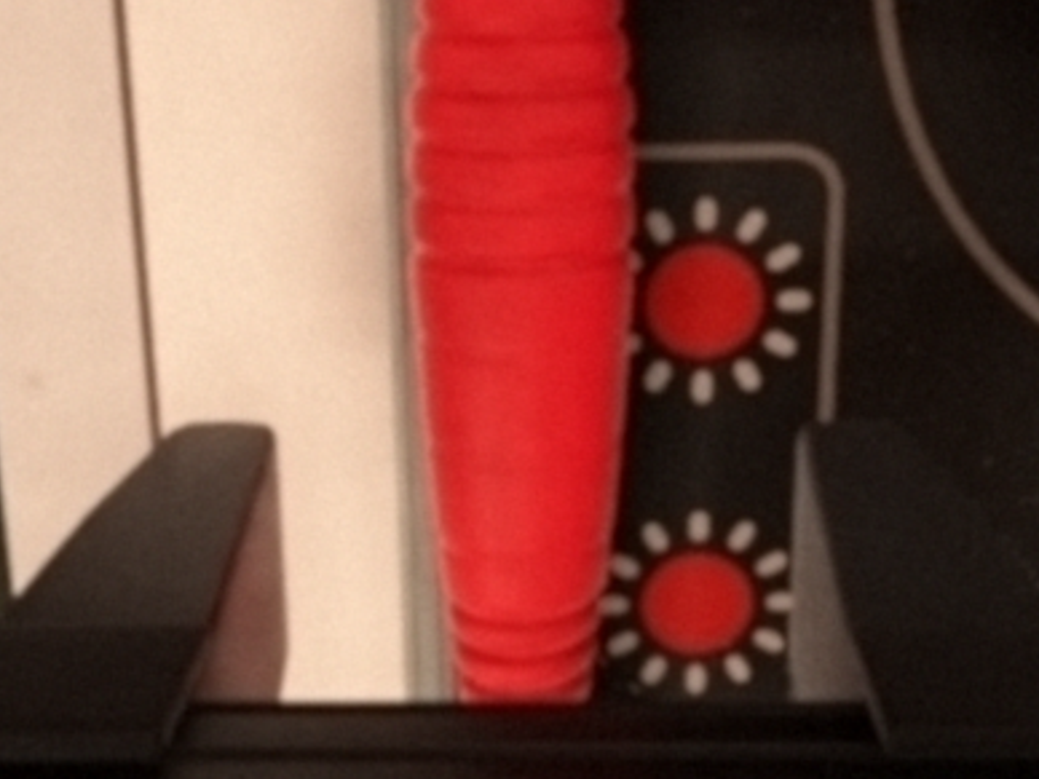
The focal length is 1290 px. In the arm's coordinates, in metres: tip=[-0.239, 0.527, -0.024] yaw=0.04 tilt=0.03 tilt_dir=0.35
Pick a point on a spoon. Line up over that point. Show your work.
Spoon: at (494, 97)
Going straight down, the gripper lands at: (539, 515)
Offset right in the picture ≈ -0.003 m
Offset up in the picture ≈ 0.042 m
Picture right, in the arm's axes = (cos(yaw), sin(yaw)) = (cos(0.04), sin(0.04)) = (0.999, 0.040)
Picture up, in the arm's axes = (-sin(yaw), cos(yaw)) = (-0.040, 0.999)
Move = offset right · picture right + offset up · picture up = -0.003 · (0.999, 0.040) + 0.042 · (-0.040, 0.999) = (-0.005, 0.042) m
New position = tip + move = (-0.239, 0.527) + (-0.005, 0.042) = (-0.244, 0.569) m
Length of the move = √((-0.005)² + 0.042²) = 0.042 m
Lined up already (within 0.02 m)? 0.042 ≥ 0.02, so no
